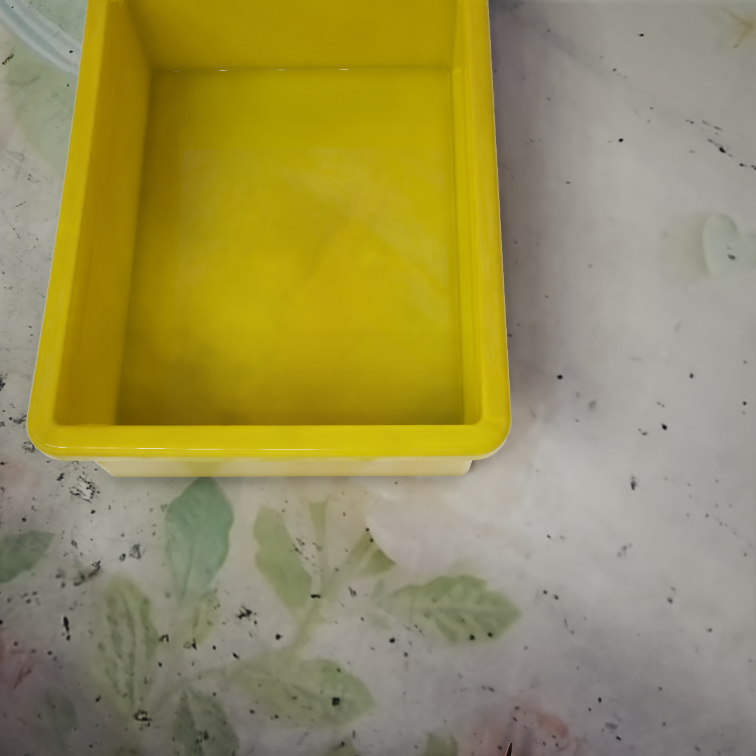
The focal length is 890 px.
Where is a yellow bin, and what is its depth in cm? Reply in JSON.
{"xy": [305, 304], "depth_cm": 42.5}
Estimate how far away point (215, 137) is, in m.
0.458
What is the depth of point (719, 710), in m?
0.362
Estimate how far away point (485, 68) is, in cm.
38.0
